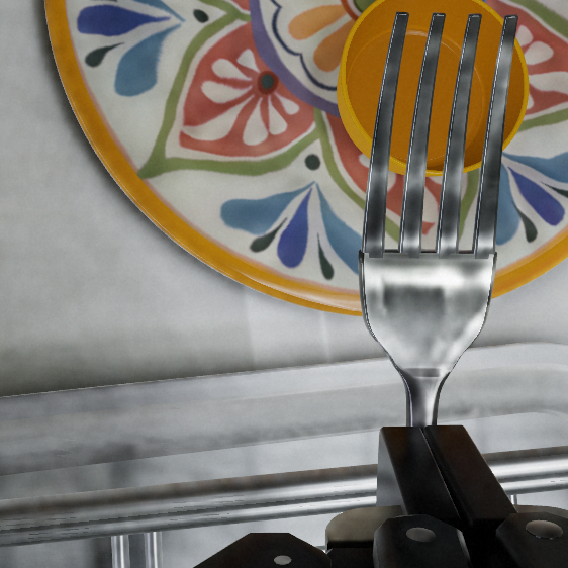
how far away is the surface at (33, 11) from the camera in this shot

355 mm.

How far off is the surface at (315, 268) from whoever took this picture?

351 mm.

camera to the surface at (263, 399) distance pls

338 mm.

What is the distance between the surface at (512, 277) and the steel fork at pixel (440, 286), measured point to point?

214 mm.

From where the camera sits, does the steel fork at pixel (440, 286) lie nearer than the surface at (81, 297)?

Yes.

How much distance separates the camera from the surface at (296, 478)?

230 mm.

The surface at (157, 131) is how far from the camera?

345 mm.

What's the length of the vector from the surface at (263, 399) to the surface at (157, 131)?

108 mm.

